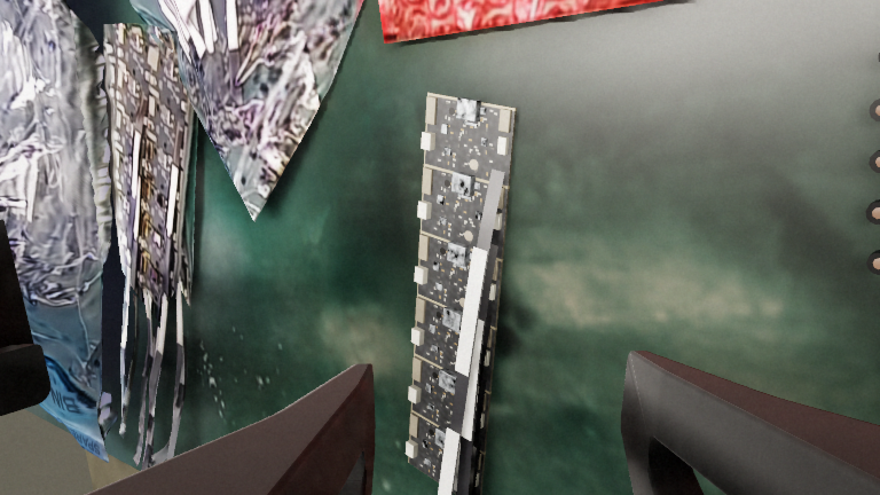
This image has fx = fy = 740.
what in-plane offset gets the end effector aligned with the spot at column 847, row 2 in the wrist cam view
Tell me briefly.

Shift it 7.1 cm to the right and 5.4 cm up.

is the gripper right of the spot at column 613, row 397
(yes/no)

No.

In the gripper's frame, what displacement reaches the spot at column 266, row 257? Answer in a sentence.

You'd move 8.4 cm to the left, 6.0 cm down and 19.5 cm forward.

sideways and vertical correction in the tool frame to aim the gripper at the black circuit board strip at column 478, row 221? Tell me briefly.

It's 0.3 cm to the right and 1.3 cm down.

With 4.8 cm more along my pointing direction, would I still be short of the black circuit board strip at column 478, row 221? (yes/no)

Yes.

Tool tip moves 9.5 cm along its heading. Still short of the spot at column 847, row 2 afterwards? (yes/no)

No.

